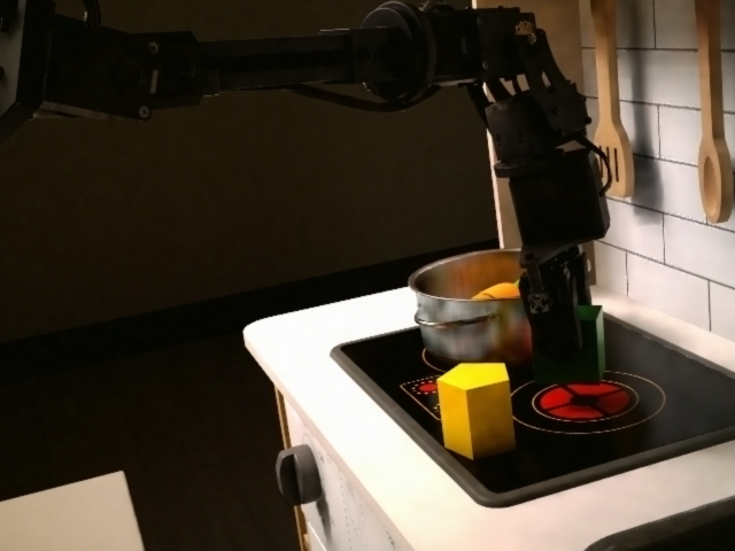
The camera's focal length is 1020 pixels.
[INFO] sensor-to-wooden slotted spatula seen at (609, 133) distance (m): 0.708
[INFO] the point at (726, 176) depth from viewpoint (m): 0.593
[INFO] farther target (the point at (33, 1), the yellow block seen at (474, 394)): yellow block seen at (474, 394)
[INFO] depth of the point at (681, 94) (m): 0.659
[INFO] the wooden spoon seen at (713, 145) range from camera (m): 0.597
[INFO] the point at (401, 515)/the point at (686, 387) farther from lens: point at (686, 387)
